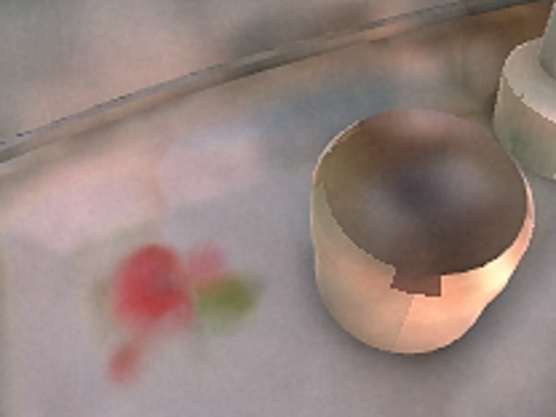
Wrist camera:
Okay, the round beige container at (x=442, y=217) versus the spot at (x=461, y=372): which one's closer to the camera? round beige container at (x=442, y=217)
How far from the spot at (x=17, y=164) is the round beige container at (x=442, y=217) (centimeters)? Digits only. 15.9
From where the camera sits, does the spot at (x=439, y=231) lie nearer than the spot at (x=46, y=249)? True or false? true
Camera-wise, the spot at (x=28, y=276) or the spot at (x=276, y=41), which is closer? spot at (x=28, y=276)
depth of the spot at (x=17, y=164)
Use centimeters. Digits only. 19.4
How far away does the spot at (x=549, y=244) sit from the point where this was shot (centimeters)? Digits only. 17.0
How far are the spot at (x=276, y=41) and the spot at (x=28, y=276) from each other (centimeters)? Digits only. 12.8
